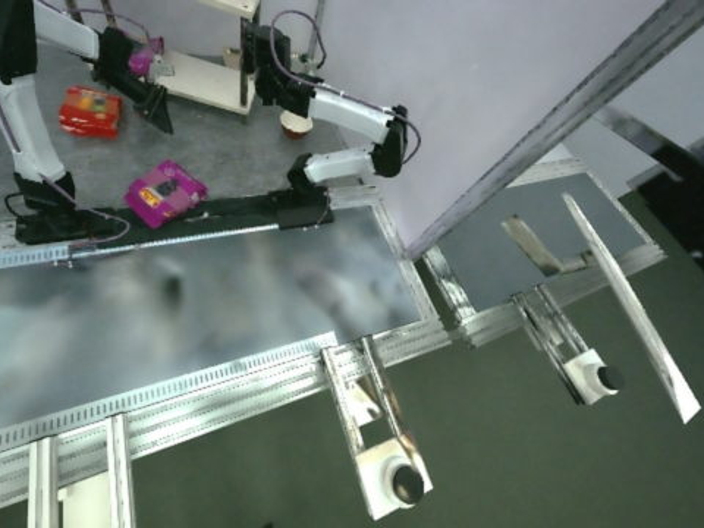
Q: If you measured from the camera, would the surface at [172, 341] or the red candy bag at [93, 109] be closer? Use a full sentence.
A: Of the two, the surface at [172, 341] and the red candy bag at [93, 109], the one nearest the camera is the surface at [172, 341].
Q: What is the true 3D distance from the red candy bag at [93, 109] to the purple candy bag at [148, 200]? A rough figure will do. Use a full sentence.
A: Taking depth into account, the red candy bag at [93, 109] and the purple candy bag at [148, 200] are 14 inches apart.
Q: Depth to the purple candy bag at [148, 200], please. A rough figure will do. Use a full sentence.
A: The purple candy bag at [148, 200] appears at a camera distance of 28 inches.
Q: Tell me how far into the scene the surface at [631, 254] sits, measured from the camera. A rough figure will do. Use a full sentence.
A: The camera is separated from the surface at [631, 254] by 57 inches.
